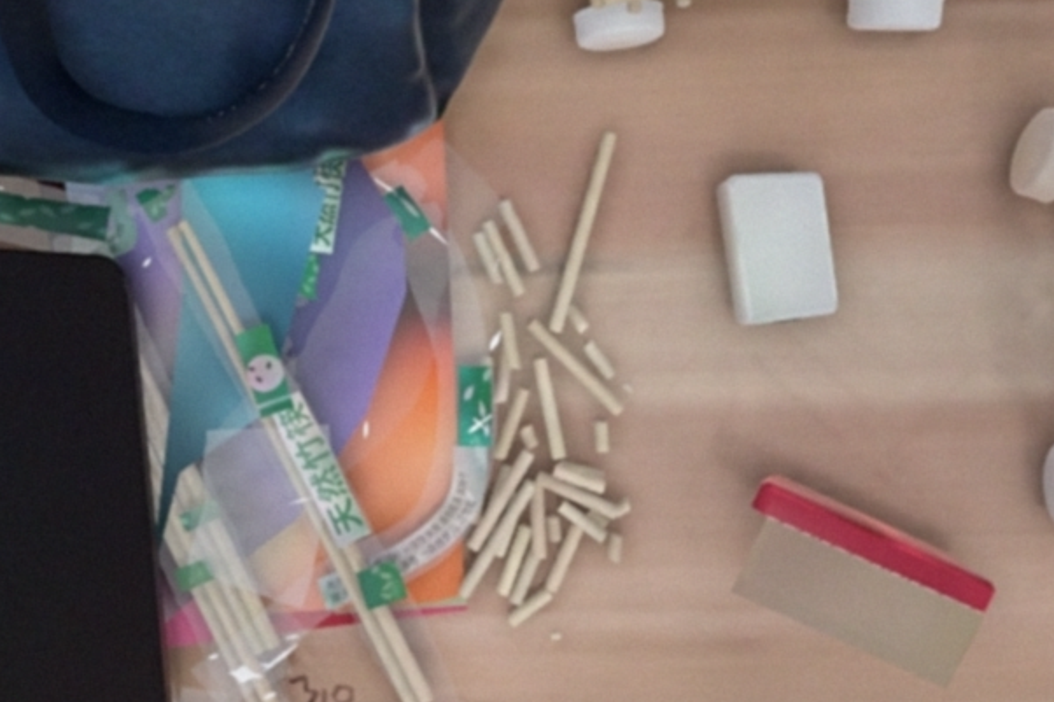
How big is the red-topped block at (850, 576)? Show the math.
True size ≈ 7.9 cm
Endpoints: (758, 535), (975, 632)
Size in the image = sqrt((975 - 758)^2 + (632 - 535)^2) = 238 px
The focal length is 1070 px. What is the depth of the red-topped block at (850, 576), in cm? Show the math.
Depth = focal length * true size / size in the image = 1070 * 7.9 / 238 = 35.5 cm
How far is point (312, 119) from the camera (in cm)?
35.2
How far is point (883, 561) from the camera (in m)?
0.348
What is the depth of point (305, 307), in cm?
38.4
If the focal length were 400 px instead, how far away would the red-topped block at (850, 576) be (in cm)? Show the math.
Depth = focal length * true size / size in the image = 400 * 7.9 / 238 = 13.3 cm
